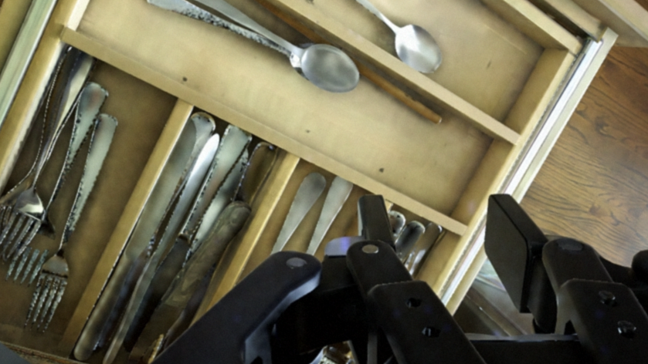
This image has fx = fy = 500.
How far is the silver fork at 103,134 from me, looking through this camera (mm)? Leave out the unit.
389
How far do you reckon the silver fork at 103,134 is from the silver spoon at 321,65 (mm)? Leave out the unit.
181
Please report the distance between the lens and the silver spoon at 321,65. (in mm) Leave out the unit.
406
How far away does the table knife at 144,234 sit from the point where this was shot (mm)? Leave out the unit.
412
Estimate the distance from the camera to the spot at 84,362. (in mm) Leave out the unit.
435
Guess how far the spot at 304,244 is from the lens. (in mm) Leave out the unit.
460
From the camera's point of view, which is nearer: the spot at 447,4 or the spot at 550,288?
spot at 550,288
